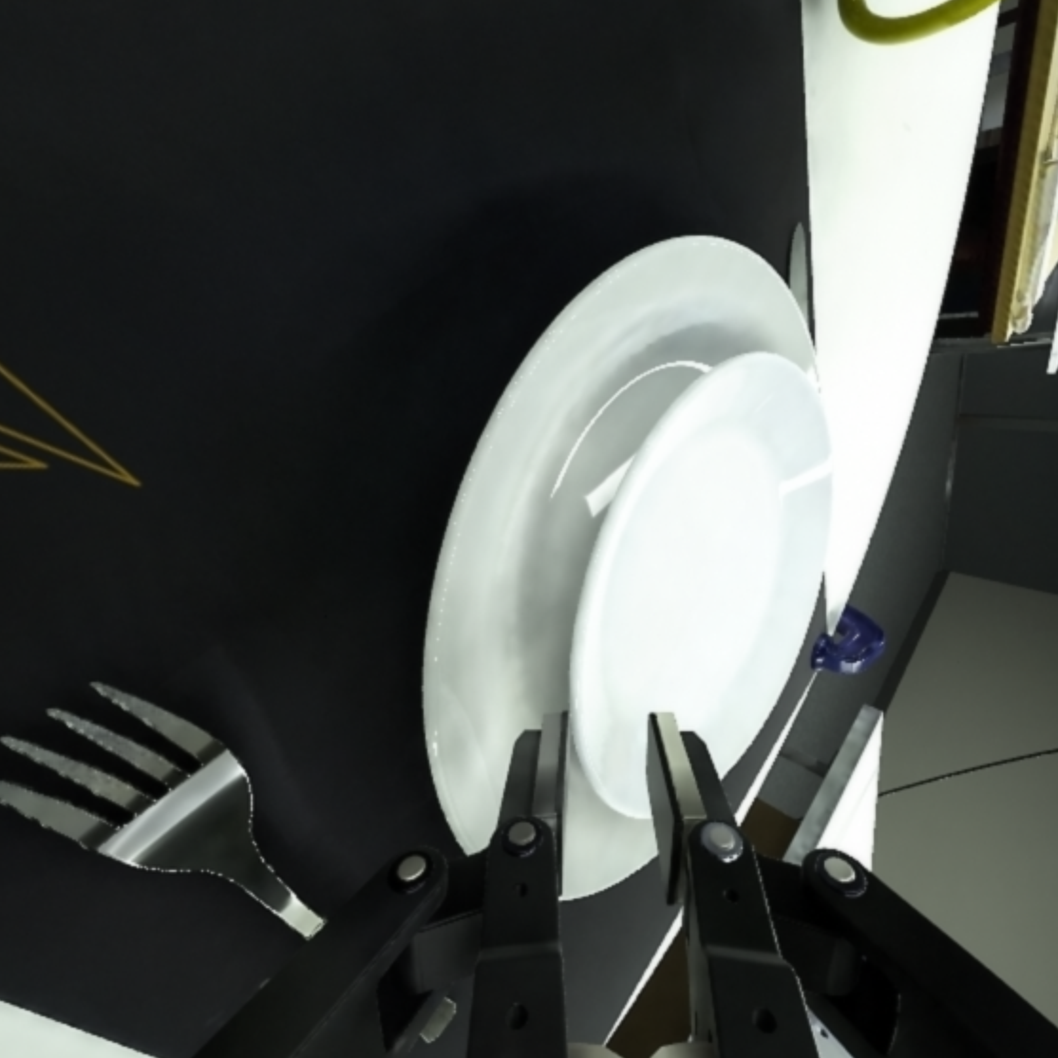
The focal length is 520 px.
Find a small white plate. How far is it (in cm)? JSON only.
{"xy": [726, 565], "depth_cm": 23.4}
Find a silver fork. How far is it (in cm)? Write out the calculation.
Position in the image: (217, 834)
Opposite edges: (127, 865), (197, 725)
Size in the image = √((197 − 127)² + (865 − 725)²) = 157 px
Real size ≈ 3.2 cm
Distance = focal length × real size / size in the image = 520 × 3.2 / 157 = 10.6 cm
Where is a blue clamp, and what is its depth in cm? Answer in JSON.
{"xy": [850, 656], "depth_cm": 40.7}
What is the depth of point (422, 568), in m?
0.14
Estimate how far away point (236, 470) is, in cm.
10.7
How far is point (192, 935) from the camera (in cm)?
11.8
